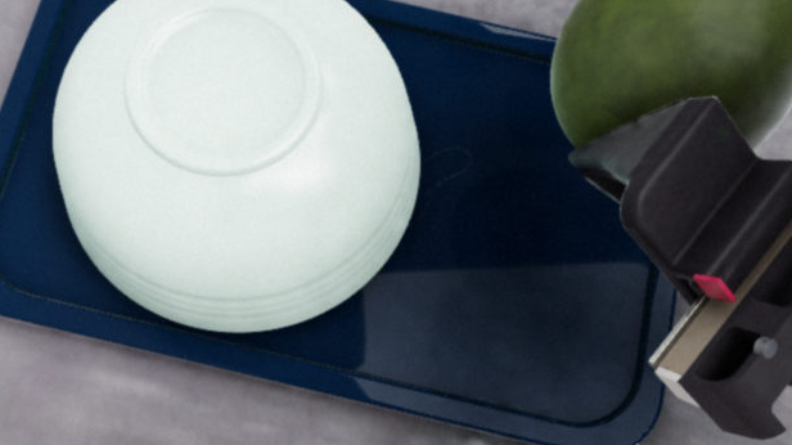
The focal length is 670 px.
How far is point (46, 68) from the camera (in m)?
0.26
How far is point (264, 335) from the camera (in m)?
0.25
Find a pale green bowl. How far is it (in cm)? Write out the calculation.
Location: (202, 111)
Endpoints: (61, 190), (410, 102)
Size in pixels = sqrt((410 - 61)^2 + (190 - 102)^2) = 360 px
Real size: about 11.7 cm
Distance = focal length * real size / size in pixels = 670 * 11.7 / 360 = 21.8 cm
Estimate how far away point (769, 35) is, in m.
0.16
